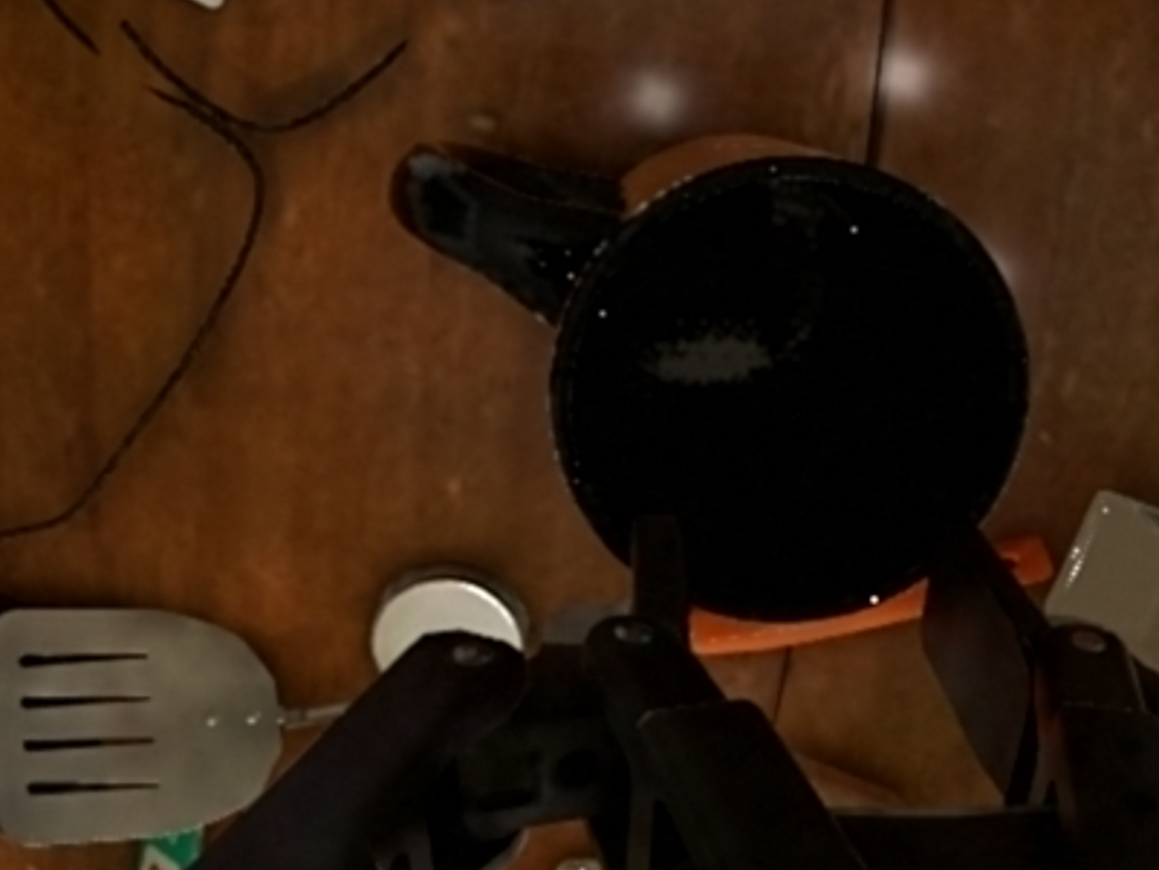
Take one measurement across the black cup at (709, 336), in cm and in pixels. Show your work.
Physical size ≈ 7.4 cm
Edge pixels: (552, 436), (930, 196)
Apparent size = √((930 - 552)² + (436 - 196)²) = 448 px
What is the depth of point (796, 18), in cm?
23.4
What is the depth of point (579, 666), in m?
0.129
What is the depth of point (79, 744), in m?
0.315
